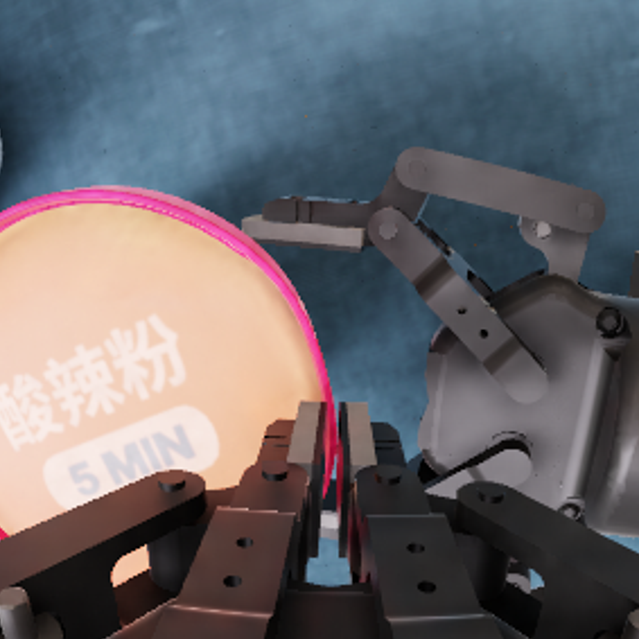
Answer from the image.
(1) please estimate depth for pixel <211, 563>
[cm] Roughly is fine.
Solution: 8 cm
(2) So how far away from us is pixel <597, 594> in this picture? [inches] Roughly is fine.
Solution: 3 in
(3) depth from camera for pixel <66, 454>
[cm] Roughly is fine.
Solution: 17 cm
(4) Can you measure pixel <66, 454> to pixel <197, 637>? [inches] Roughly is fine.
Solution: 5 in
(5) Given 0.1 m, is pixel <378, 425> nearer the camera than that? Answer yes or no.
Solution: no
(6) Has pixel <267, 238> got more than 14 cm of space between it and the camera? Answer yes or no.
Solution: yes
